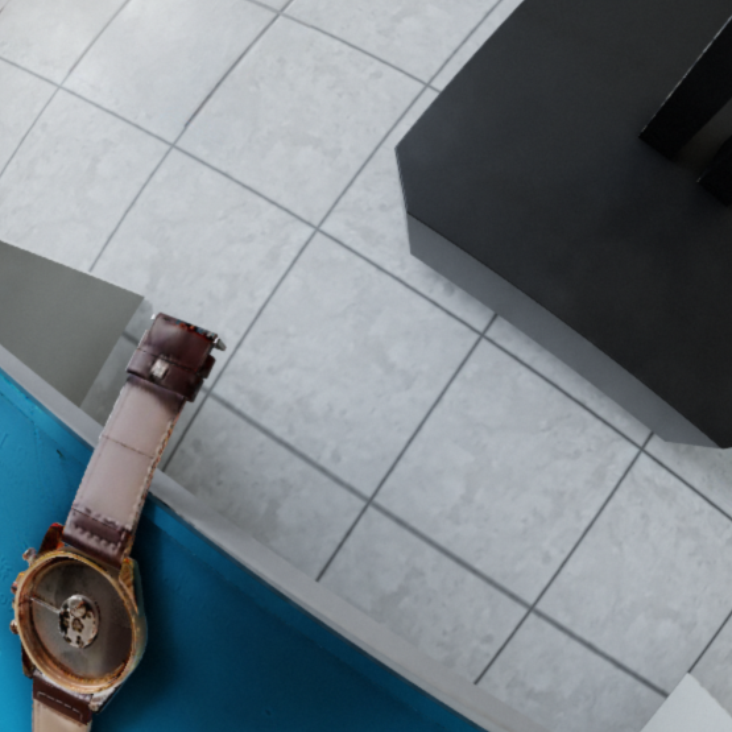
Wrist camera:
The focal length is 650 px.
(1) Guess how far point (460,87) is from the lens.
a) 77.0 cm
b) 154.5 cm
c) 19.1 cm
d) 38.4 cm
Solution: a) 77.0 cm
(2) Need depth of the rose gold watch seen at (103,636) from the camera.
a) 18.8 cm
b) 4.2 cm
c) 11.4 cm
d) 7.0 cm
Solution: a) 18.8 cm
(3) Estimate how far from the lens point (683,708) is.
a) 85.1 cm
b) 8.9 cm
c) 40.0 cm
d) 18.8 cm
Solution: a) 85.1 cm
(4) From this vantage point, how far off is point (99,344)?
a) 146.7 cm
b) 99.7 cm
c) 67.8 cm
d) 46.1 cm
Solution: b) 99.7 cm
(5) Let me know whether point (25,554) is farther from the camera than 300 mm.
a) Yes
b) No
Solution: b) No
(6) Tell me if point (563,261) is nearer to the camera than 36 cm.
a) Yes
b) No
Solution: b) No
